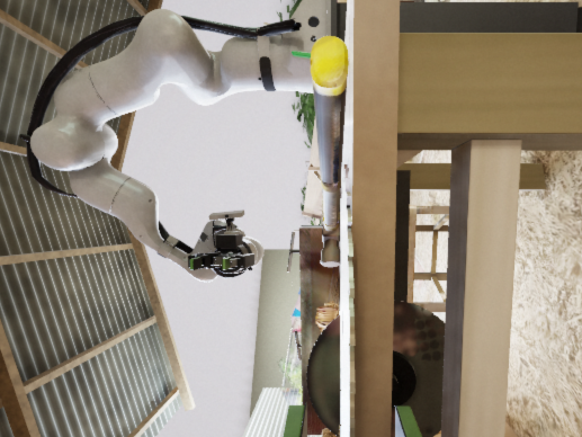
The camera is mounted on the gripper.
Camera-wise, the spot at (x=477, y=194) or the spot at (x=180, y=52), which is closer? the spot at (x=477, y=194)
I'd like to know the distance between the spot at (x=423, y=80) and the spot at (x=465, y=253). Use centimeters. 13.5 cm
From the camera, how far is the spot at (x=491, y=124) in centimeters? 22.3 cm
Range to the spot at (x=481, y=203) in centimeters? 23.9 cm
